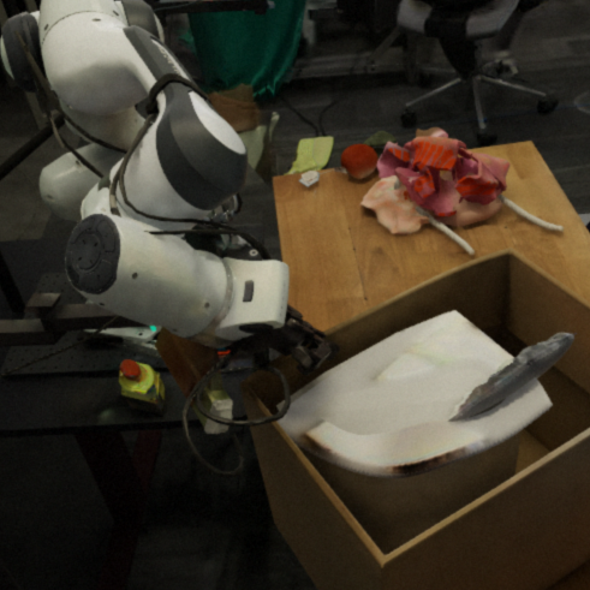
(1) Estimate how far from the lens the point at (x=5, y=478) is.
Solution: About 2.29 meters.
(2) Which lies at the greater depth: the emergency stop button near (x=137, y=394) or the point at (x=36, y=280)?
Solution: The point at (x=36, y=280).
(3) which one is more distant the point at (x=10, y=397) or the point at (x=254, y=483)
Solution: The point at (x=254, y=483).
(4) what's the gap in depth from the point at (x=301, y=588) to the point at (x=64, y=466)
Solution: About 0.35 meters.
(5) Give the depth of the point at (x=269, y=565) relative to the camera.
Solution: About 2.00 meters.
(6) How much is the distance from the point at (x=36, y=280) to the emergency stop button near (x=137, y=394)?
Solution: About 0.54 meters.
